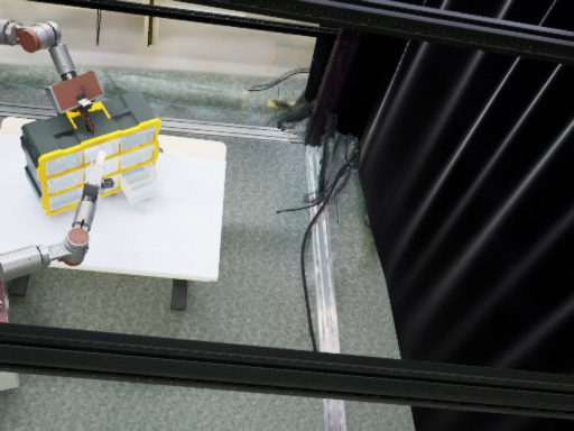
Operator: What's the camera depth reading for the point at 231,80, in m?
Robot: The point at 231,80 is at a depth of 3.75 meters.
Operator: Hey, which is nearer the camera, the point at 524,143 or the point at 405,346?
Robot: From the camera's viewpoint, the closer of the point at 524,143 and the point at 405,346 is the point at 524,143.
Operator: What depth does the camera see the point at 175,393 at, in m?
Robot: Relative to the camera, the point at 175,393 sits at a depth of 2.78 meters.
